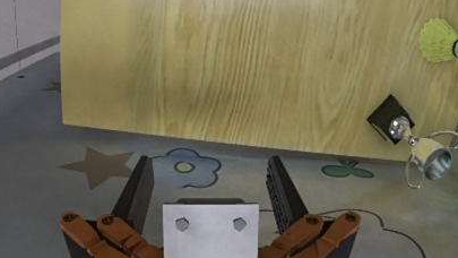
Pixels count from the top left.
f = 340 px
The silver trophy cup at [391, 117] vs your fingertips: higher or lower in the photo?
higher
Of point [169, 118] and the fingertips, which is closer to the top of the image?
point [169, 118]
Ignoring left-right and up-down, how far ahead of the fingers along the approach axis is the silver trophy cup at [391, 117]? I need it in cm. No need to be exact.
17
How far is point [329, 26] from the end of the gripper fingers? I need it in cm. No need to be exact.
27
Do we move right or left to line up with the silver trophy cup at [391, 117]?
right
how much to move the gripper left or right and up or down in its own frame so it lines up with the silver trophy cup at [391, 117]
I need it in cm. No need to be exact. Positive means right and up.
(24, -3)
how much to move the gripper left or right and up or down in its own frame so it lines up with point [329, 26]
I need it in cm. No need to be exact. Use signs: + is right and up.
(15, 7)
